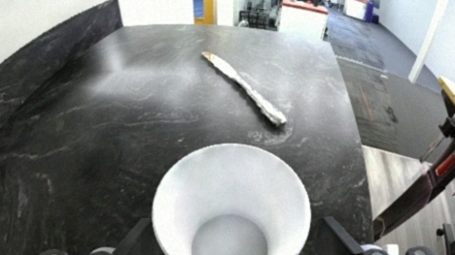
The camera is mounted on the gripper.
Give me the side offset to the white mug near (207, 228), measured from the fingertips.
0.9 in to the left.

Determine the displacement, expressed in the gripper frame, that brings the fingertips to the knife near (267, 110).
1.6 in to the right, then 2.9 in up, then 5.8 in forward.

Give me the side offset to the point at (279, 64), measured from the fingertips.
3.2 in to the right.

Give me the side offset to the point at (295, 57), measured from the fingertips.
4.7 in to the right.

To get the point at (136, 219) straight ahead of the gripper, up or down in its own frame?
Down.

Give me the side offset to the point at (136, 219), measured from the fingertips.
3.4 in to the left.

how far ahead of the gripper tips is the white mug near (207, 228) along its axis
1.7 in.

